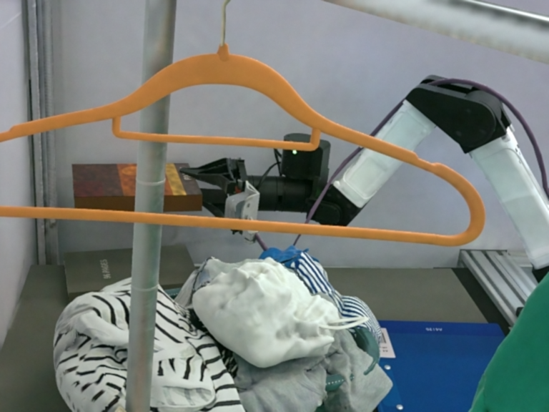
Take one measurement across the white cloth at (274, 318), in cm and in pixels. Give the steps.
Physical span ≈ 15.5 cm
Edge pixels: (212, 280), (327, 351)
Span in pixels = √((327 − 212)² + (351 − 280)²) = 135 px
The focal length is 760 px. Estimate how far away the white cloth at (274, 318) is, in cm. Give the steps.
Distance = focal length × physical span ÷ span in pixels = 760 × 15.5 ÷ 135 = 87.3 cm
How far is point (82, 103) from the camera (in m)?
1.211
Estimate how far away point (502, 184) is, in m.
1.056
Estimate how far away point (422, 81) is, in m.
1.092
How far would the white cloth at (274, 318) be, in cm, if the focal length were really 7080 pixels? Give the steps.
Distance = focal length × physical span ÷ span in pixels = 7080 × 15.5 ÷ 135 = 812.9 cm
